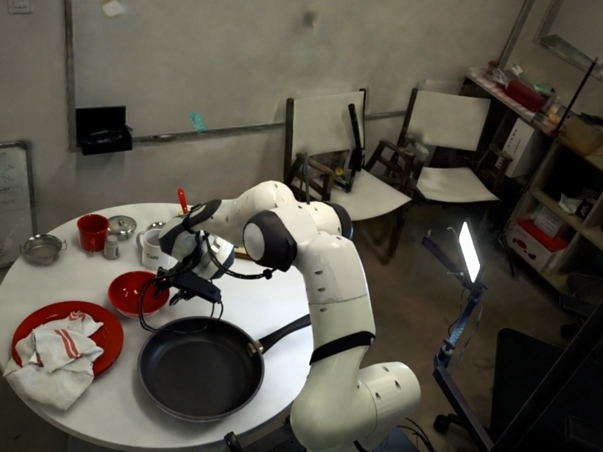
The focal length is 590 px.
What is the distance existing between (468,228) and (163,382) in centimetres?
84.4

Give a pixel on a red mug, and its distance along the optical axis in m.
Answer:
(89, 224), 1.778 m

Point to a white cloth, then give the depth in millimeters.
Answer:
(55, 368), 1361 millimeters

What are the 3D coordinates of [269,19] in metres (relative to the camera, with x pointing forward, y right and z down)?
(2.545, -0.139, -0.900)

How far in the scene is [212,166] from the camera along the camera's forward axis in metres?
2.92

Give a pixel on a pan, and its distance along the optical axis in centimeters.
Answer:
(214, 390), 146.8 centimeters

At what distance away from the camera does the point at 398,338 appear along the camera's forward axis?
9.061 feet

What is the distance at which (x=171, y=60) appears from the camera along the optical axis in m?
2.43

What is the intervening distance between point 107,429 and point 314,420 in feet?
2.03

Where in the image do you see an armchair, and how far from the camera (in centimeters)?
[444, 192], 314.2 centimeters

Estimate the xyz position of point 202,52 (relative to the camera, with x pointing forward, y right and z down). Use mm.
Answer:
(2481, -418, -735)

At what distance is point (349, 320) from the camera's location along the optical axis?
986mm

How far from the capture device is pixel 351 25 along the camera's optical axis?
9.197 ft

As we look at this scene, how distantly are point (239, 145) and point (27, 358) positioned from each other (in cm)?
172.9

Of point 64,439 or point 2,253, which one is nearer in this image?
point 64,439

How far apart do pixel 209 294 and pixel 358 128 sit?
1.71 metres

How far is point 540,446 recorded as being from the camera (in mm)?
1851

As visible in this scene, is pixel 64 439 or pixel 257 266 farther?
pixel 64 439

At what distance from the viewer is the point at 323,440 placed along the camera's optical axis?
0.95 m

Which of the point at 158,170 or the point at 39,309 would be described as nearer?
the point at 39,309

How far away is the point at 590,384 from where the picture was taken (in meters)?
2.08
